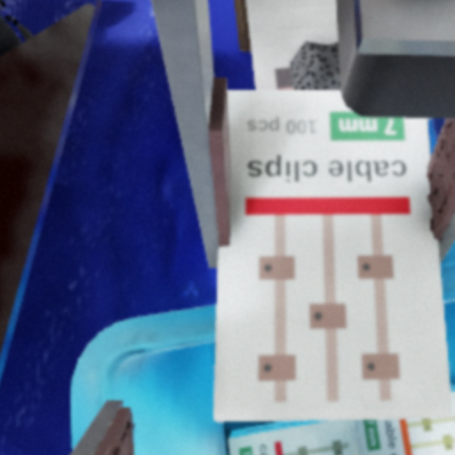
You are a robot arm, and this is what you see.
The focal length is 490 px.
Query: Give the distance from the end effector fingertips to the small white cable clip box at pixel <286, 291>. I need it in cm.
Result: 4.1 cm
Query: Are my fingertips within 7 cm of the surface at <431, 351>? Yes or no?
Result: yes
Query: From the fingertips, how far forward (along the gripper axis) is the surface at <89, 415> (cm)?
Result: 8.5 cm
Query: left/right distance from the fingertips to the surface at <89, 415>
I need it in cm.
Result: left: 9.2 cm
